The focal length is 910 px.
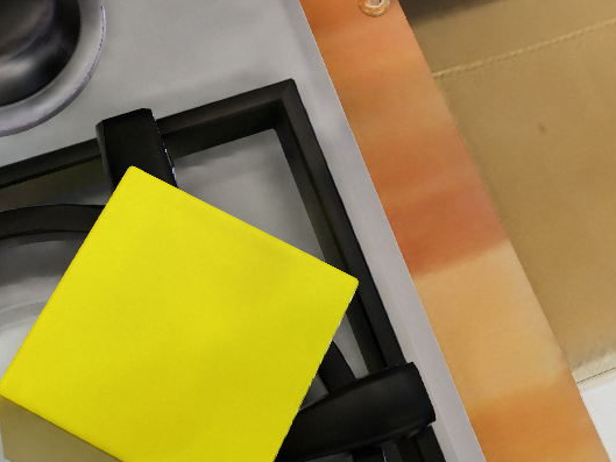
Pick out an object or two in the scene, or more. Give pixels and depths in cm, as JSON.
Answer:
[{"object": "yellow block", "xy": [121, 406], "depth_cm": 13.2}]

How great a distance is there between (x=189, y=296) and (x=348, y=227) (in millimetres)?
47

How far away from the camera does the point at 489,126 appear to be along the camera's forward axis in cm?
30.7

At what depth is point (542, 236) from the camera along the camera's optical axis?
0.301 metres

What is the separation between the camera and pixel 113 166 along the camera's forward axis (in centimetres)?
16.7

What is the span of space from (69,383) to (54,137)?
0.072m

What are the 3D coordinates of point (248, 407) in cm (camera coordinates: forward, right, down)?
(13.4, -0.9, 2.5)

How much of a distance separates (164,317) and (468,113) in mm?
195

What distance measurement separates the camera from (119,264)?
0.138m

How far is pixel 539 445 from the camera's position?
0.194 metres

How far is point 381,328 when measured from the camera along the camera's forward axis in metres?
0.170

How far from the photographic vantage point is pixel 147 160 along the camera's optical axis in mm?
167

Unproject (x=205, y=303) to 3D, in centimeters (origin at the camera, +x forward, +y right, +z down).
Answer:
(13.7, -1.5, 1.1)

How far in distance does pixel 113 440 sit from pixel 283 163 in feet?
0.253

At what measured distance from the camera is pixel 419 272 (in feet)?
0.661
